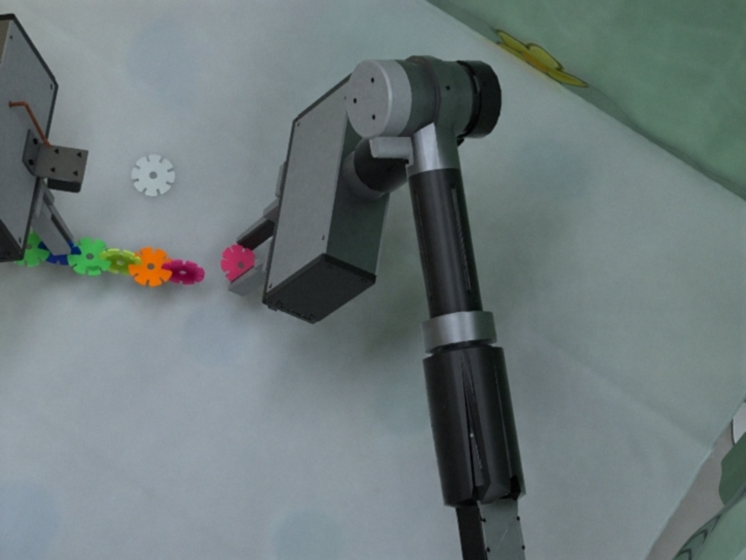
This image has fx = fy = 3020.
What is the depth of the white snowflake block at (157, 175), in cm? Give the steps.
Actual span: about 3.2 cm
Endpoints: (131, 175), (174, 175)
Apparent span = 174 - 131 = 43 px
Distance = focal length * actual span / apparent span = 3020 * 3.2 / 43 = 224.7 cm
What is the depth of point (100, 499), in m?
2.205
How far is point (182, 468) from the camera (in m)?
2.213
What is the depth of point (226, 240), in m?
2.258
